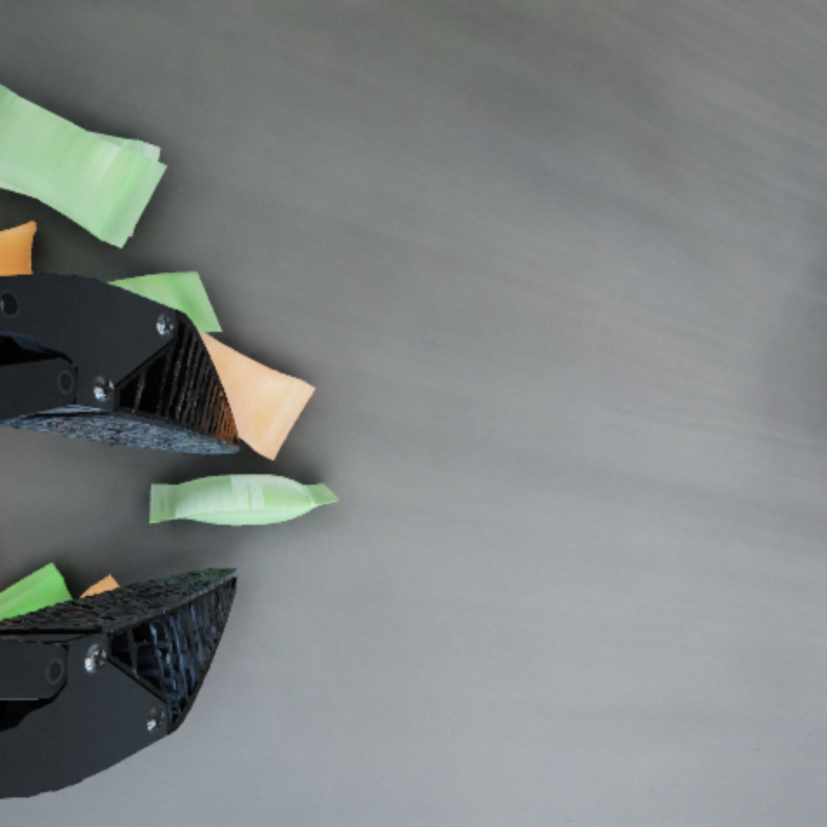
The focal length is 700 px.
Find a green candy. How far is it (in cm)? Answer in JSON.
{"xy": [191, 501], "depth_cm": 18.1}
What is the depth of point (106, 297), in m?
0.128
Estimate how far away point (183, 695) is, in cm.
15.1
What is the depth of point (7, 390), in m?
0.104
